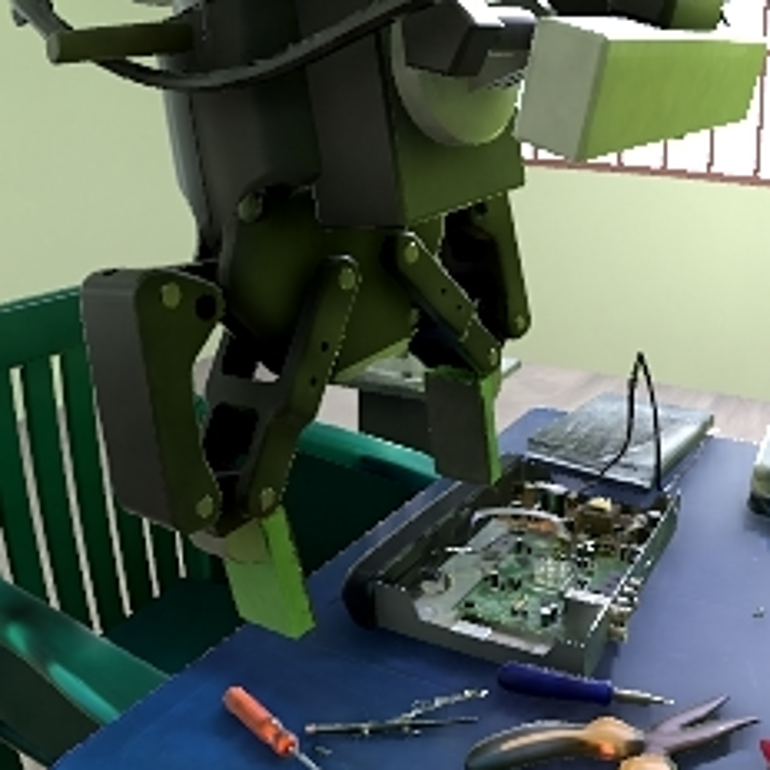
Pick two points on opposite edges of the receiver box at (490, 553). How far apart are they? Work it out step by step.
Actual size ≈ 18.1 cm
Edges: (394, 531), (642, 590)
Size in pixels = sqrt((642 - 394)^2 + (590 - 531)^2) = 255 px
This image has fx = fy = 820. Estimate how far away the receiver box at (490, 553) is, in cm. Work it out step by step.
Depth = focal length * actual size / size in pixels = 820 * 18.1 / 255 = 58.2 cm
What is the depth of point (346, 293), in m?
0.20
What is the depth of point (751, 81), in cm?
17.1
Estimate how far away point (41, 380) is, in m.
0.78
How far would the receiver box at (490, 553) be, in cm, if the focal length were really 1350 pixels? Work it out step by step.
Depth = focal length * actual size / size in pixels = 1350 * 18.1 / 255 = 95.8 cm
